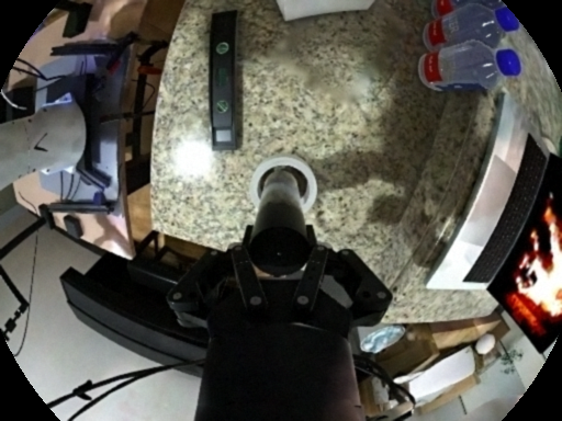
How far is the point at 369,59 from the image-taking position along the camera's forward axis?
0.787 feet

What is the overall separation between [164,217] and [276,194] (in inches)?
10.58

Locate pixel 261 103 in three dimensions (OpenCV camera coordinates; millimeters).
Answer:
(-28, -157, 280)

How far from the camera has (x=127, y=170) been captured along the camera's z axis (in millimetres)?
454

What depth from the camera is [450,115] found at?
0.791 ft

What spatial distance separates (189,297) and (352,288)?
11.0 centimetres

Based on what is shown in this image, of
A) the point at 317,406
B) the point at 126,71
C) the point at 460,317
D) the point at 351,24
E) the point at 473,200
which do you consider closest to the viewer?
the point at 317,406

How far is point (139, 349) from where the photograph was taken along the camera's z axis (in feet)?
2.767

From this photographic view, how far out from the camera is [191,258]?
1501mm

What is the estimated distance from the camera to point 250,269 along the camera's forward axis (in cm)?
13.0

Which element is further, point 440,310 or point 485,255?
point 440,310

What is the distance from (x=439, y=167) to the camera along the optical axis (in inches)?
10.47

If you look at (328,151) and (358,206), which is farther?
(358,206)

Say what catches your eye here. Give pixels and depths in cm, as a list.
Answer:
- cylindrical container (283, 188): 24.2 cm
- blue capped water bottle (438, 72): 18.8 cm
- black spirit level (224, 55): 23.5 cm
- open laptop (515, 195): 18.1 cm

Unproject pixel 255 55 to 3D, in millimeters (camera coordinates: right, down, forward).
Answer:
(-38, -227, 247)

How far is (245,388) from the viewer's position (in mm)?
49

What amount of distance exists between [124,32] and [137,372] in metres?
0.571

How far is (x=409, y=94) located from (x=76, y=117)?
2.030 ft
